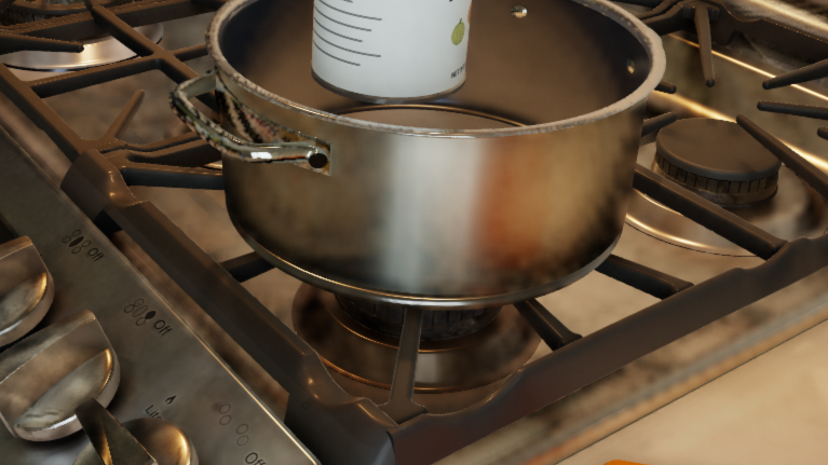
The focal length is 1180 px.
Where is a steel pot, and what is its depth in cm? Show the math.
Location: (530, 221)
Edge pixels: (199, 76), (632, 184)
Size in the image = sqrt((632 - 199)^2 + (184 - 76)^2) = 446 px
Actual size ≈ 20.7 cm
Distance = focal length * actual size / size in the image = 1180 * 20.7 / 446 = 54.8 cm
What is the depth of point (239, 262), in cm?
55.1
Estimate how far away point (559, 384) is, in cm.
48.9
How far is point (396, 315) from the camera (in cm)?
59.6
